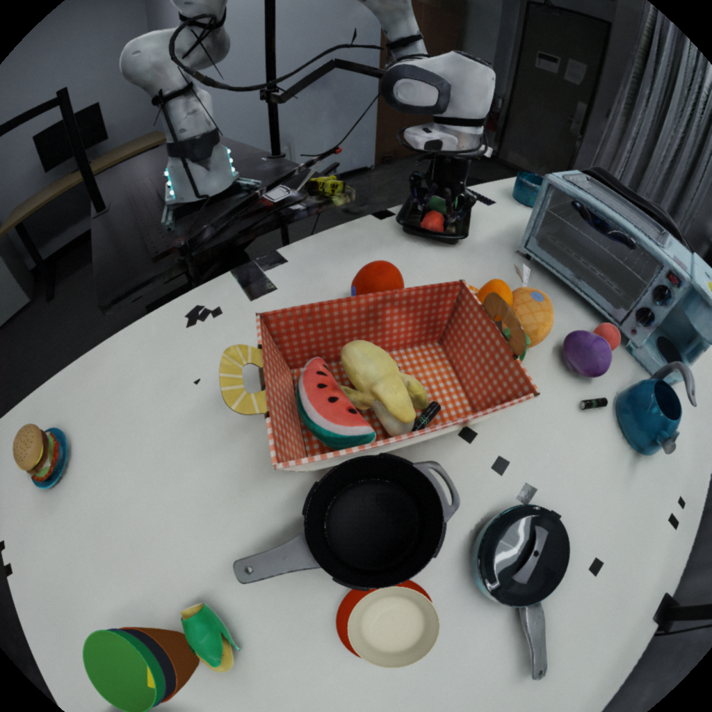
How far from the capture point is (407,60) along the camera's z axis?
34.2 centimetres

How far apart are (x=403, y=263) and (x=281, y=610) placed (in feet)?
1.825

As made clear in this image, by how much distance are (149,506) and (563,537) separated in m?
0.469

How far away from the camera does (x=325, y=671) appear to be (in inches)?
7.87

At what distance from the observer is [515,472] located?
0.332 m

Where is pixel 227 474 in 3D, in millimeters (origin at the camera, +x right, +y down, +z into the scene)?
(-147, 136, 326)

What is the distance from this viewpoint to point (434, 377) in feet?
1.312

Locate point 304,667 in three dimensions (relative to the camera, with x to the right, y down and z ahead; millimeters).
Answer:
(-50, 306, 202)

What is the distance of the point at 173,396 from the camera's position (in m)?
0.383

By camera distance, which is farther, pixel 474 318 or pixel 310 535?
pixel 474 318

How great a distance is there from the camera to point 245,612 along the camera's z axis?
0.767ft

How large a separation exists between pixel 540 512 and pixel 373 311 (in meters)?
0.300

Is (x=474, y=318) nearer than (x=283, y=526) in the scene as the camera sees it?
No

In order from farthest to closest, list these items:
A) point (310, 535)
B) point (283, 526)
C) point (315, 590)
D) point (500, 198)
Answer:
point (500, 198), point (283, 526), point (315, 590), point (310, 535)

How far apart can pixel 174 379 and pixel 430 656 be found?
1.529 feet

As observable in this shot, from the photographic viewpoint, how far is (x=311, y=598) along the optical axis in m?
0.250

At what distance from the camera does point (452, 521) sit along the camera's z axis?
300 mm
